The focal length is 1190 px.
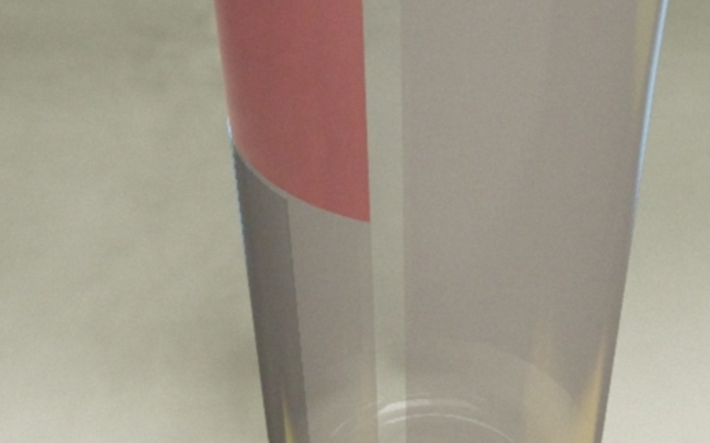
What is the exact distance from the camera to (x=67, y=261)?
0.876ft

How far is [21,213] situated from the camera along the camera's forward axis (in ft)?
0.92

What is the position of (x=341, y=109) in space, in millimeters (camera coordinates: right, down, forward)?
(-1, -12, 129)

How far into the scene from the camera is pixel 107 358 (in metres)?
0.24

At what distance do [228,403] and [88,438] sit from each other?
0.088ft

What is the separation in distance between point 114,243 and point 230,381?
53 millimetres

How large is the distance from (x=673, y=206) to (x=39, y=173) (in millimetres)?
152

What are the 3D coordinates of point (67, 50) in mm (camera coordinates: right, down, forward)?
(-79, -48, 337)

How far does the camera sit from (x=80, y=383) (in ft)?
0.78

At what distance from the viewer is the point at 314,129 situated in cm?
13.3

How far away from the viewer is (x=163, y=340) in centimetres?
24.6

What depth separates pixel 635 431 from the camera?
22.2cm

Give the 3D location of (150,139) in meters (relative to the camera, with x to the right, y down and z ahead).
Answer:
(-0.051, -0.021, 0.302)

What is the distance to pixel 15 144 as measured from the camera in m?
0.30

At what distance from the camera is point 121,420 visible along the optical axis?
230 mm
